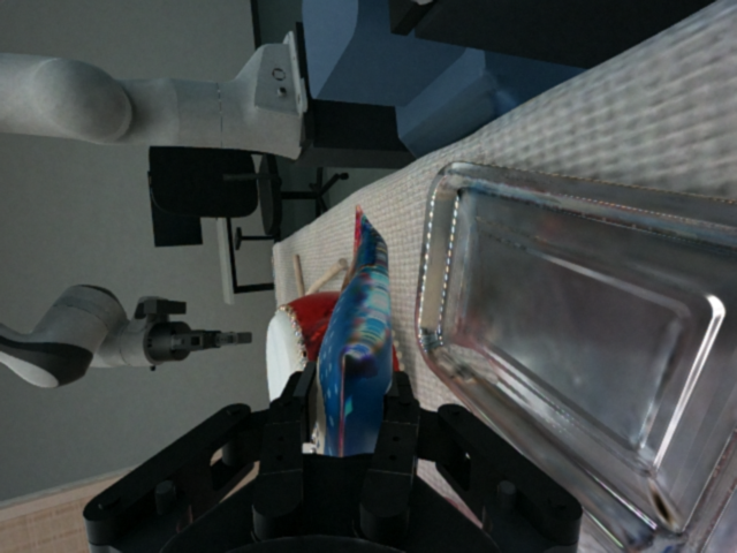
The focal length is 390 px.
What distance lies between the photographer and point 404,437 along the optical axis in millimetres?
123

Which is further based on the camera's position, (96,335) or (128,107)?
(96,335)

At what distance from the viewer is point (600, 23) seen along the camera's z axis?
377 mm

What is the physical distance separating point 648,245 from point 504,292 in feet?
0.348

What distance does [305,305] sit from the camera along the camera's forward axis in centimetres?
45.9

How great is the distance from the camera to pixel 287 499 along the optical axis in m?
0.095

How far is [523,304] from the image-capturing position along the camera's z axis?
275 millimetres

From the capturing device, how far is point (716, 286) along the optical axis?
172 millimetres

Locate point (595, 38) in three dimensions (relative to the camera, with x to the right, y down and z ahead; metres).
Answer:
(0.238, -0.248, 0.404)

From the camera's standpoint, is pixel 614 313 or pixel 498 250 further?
pixel 498 250

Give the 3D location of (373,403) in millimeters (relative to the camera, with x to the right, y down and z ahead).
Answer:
(2, 50, 153)

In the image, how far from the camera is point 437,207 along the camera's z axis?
1.103ft

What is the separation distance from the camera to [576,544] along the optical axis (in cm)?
10.1

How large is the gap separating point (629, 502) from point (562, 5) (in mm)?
389

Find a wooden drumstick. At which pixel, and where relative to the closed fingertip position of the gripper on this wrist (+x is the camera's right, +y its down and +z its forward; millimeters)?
[318,282], offset (-81, -42, 502)

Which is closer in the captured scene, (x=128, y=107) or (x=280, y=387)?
(x=280, y=387)

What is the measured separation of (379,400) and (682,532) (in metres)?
0.175

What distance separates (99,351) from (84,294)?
11.5 centimetres
